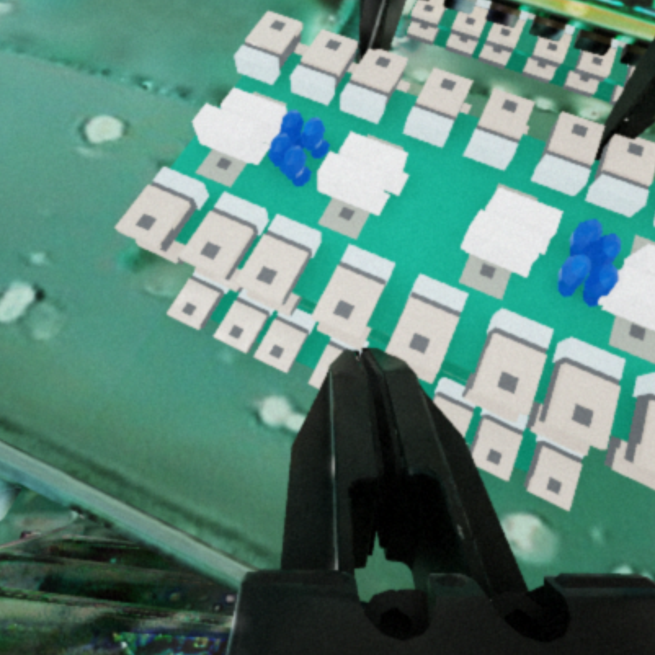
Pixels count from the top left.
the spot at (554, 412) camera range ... 0.089 m
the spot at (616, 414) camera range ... 0.096 m
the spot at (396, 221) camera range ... 0.116 m
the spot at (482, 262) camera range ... 0.111 m
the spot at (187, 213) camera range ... 0.111 m
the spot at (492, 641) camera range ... 0.024 m
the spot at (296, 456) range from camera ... 0.066 m
